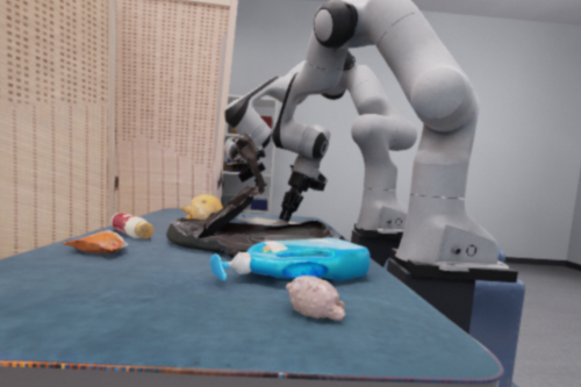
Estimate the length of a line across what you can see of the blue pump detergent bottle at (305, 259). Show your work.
Physical span ≈ 21.4 cm
Edges: (250, 259), (369, 259)
Span in pixels = 369 - 250 = 119 px
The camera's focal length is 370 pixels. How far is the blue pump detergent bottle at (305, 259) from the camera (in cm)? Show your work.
Depth = focal length * physical span / span in pixels = 370 * 21.4 / 119 = 66.5 cm
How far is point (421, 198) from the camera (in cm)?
77.4
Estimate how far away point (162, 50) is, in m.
1.66
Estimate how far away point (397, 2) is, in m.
0.78
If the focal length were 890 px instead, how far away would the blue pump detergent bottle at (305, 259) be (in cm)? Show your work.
Depth = focal length * physical span / span in pixels = 890 * 21.4 / 119 = 160.1 cm
